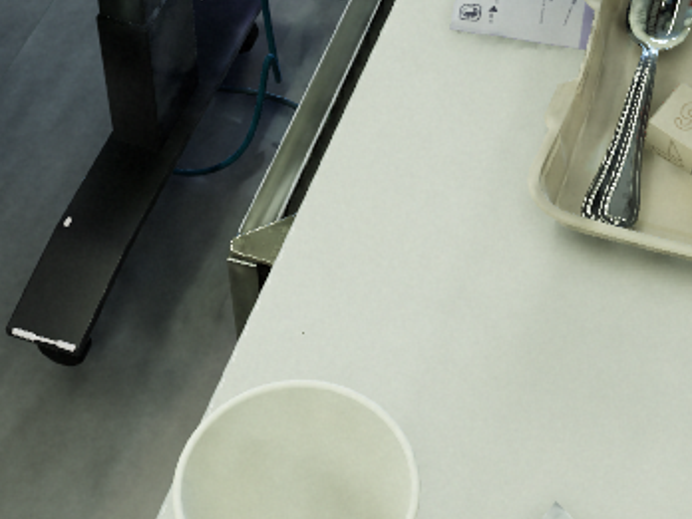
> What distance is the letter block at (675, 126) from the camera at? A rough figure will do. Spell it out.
thirty-two inches
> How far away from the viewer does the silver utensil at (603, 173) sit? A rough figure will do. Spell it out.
thirty-two inches
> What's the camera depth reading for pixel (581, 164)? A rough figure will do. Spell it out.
thirty-three inches
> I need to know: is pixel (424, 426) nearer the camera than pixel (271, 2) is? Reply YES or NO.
YES
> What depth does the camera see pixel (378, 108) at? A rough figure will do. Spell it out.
thirty-four inches
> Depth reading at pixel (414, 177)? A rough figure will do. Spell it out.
thirty-two inches
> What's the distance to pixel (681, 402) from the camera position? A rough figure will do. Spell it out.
twenty-nine inches
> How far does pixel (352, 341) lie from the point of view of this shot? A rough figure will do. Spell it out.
thirty inches
